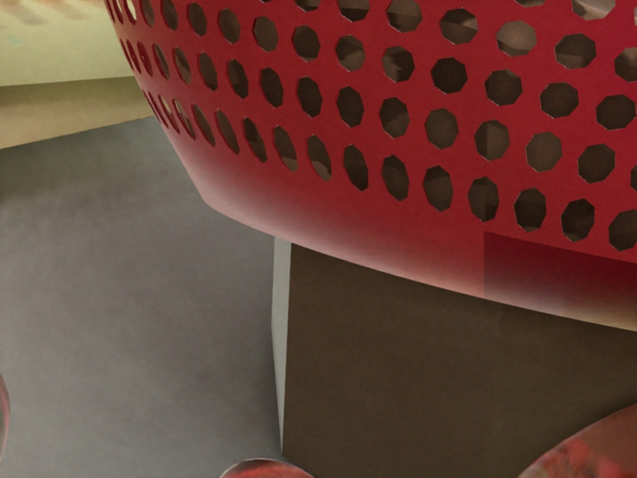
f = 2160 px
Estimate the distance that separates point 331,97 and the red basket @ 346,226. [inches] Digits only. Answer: 1.9
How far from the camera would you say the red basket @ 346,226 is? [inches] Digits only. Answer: 24.9
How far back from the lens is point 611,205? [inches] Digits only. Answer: 22.9
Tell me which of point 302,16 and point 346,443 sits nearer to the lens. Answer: point 302,16
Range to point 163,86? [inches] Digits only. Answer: 26.4
